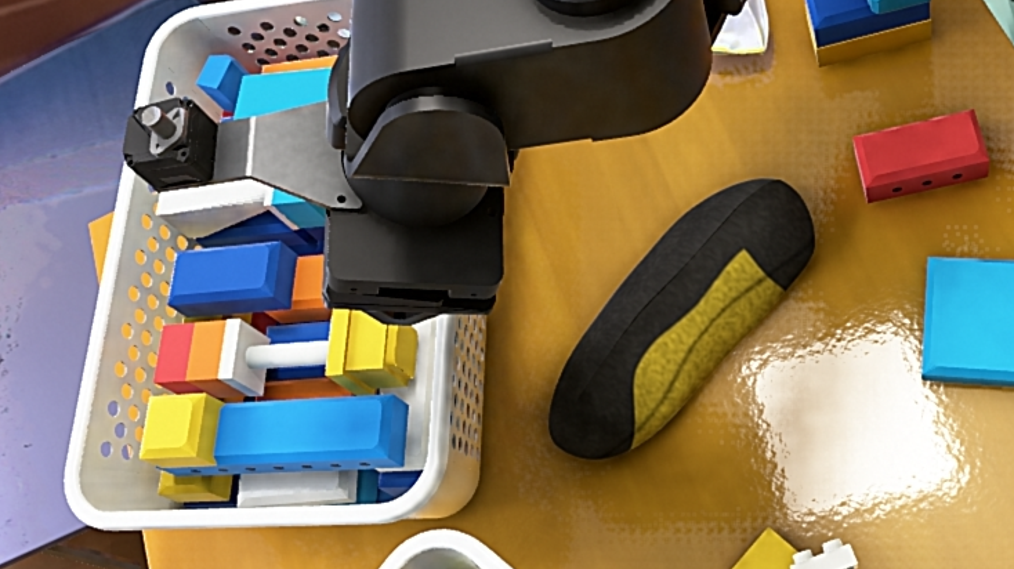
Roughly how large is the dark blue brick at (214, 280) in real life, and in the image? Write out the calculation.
Real size: about 6.7 cm
Endpoints: (171, 284), (295, 274)
Apparent size = sqrt((295 - 171)^2 + (284 - 274)^2) = 124 px
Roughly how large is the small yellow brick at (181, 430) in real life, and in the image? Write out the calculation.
Real size: about 3.5 cm
Endpoints: (145, 424), (216, 436)
Apparent size = sqrt((216 - 145)^2 + (436 - 424)^2) = 72 px
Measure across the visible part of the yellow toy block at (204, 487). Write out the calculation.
Real size: about 3.7 cm
Endpoints: (159, 486), (230, 489)
Apparent size = sqrt((230 - 159)^2 + (489 - 486)^2) = 71 px
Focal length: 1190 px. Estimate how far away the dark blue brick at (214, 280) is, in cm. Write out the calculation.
Depth = focal length * real size / apparent size = 1190 * 6.7 / 124 = 64.3 cm
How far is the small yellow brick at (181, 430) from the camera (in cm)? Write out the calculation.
Depth = focal length * real size / apparent size = 1190 * 3.5 / 72 = 57.8 cm
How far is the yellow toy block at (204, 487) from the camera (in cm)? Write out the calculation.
Depth = focal length * real size / apparent size = 1190 * 3.7 / 71 = 62.0 cm
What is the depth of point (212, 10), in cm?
69.9
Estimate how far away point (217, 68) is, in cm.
69.4
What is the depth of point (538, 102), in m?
0.37
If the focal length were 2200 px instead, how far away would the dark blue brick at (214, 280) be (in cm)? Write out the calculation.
Depth = focal length * real size / apparent size = 2200 * 6.7 / 124 = 118.9 cm
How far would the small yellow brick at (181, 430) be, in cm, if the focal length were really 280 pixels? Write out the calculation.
Depth = focal length * real size / apparent size = 280 * 3.5 / 72 = 13.6 cm
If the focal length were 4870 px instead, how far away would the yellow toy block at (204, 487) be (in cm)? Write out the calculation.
Depth = focal length * real size / apparent size = 4870 * 3.7 / 71 = 253.8 cm
